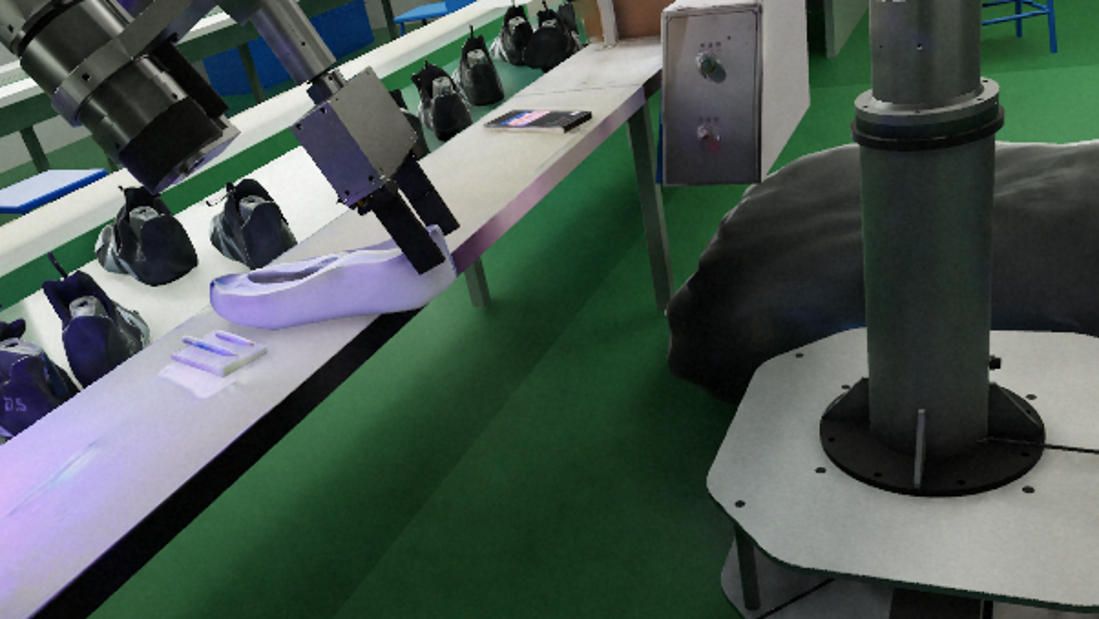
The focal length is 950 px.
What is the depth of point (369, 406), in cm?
215.5
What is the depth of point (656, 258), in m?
2.216
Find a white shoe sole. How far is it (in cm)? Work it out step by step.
Pixel: (345, 285)
Edges: (219, 315), (452, 260)
Size in the image = √((452 − 219)² + (315 − 260)²) = 239 px
True size ≈ 24.4 cm
Depth = focal length × true size ÷ size in the image = 950 × 24.4 ÷ 239 = 97.0 cm
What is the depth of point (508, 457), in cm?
186.1
